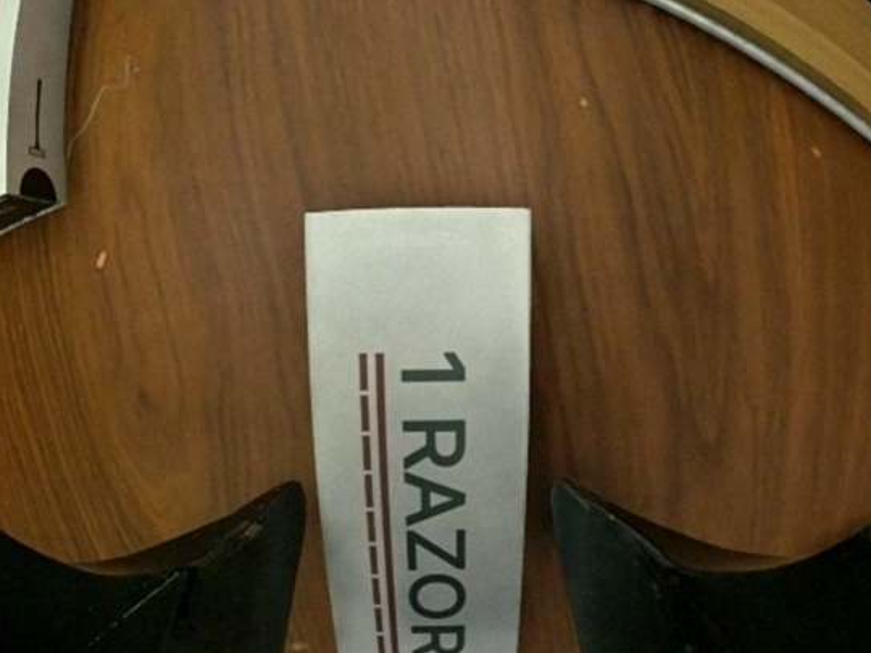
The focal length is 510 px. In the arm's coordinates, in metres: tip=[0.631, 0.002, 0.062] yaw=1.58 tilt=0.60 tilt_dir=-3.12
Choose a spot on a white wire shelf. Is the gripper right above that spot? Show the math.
White wire shelf: at (683, 12)
Going straight down, the gripper lands at: (429, 453)
Error right in the image ≈ 0.089 m
Error up in the image ≈ 0.156 m
Image right, in the arm's axes = (cos(yaw), sin(yaw)) = (cos(1.58), sin(1.58)) = (-0.009, 1.000)
Image up, in the arm's axes = (-sin(yaw), cos(yaw)) = (-1.000, -0.009)
Move = error right · image right + error up · image up = 0.089 · (-0.009, 1.000) + 0.156 · (-1.000, -0.009) = (-0.157, 0.088) m
New position = tip + move = (0.631, 0.002) + (-0.157, 0.088) = (0.474, 0.090) m
Length of the move = √((-0.157)² + 0.088²) = 0.180 m
Lined up (within 0.02 m)? 0.180 ≥ 0.02, so no
